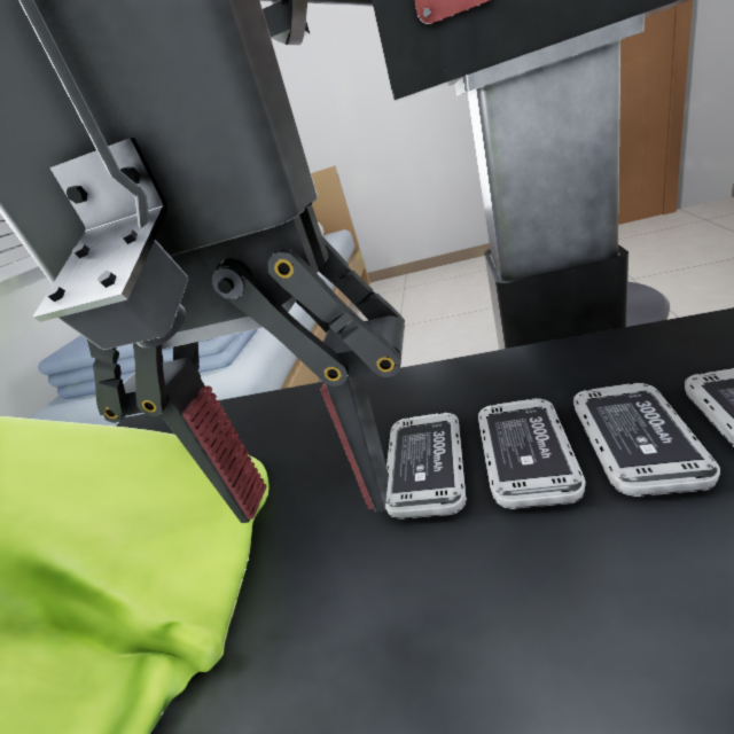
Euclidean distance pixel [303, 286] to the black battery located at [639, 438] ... 27.9 cm.
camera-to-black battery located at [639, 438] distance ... 29.3 cm.
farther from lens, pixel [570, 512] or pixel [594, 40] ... Pixel [594, 40].
